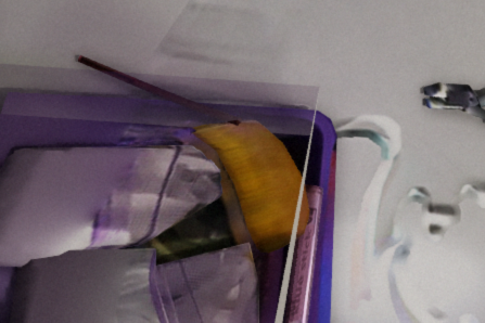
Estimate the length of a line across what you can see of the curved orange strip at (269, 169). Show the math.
Real size ≈ 4.1 cm
Endpoints: (235, 189), (290, 158)
Size in the image = sqrt((290 - 235)^2 + (189 - 158)^2) = 63 px
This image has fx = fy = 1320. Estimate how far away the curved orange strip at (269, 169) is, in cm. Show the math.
Distance from the camera = focal length * real size / size in the image = 1320 * 4.1 / 63 = 85.9 cm
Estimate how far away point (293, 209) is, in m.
0.818
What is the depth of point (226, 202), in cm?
83.5
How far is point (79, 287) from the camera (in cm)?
79.0
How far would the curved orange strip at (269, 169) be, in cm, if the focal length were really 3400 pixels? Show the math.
Distance from the camera = focal length * real size / size in the image = 3400 * 4.1 / 63 = 221.3 cm
